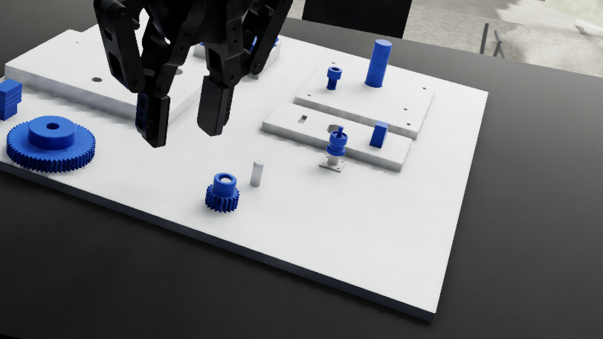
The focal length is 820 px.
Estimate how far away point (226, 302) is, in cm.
48.4
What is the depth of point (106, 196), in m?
0.553
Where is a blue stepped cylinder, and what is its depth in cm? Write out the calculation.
Pixel: (337, 143)
Edge pixels: (334, 155), (341, 125)
Span in pixels = sqrt((341 - 334)^2 + (155 - 125)^2) = 31 px
Physical span ≈ 2.4 cm
Distance = focal length * physical span / span in pixels = 820 * 2.4 / 31 = 63.5 cm
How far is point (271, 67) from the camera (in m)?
0.797
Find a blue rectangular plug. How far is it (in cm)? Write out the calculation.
Pixel: (7, 91)
Edge pixels: (7, 79), (7, 119)
Span in pixels = 119 - 79 = 40 px
Physical span ≈ 3.0 cm
Distance = focal length * physical span / span in pixels = 820 * 3.0 / 40 = 61.5 cm
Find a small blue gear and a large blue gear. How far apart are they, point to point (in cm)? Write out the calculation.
Small blue gear: pixel (227, 195), depth ≈ 55.4 cm
Large blue gear: pixel (51, 148), depth ≈ 57.7 cm
Difference in the image plane ≈ 12.7 cm
Depth difference = 57.7 - 55.4 = 2.3 cm
Total distance = sqrt(difference in the image plane^2 + depth difference^2) = sqrt(12.7^2 + 2.3^2) = 12.9 cm
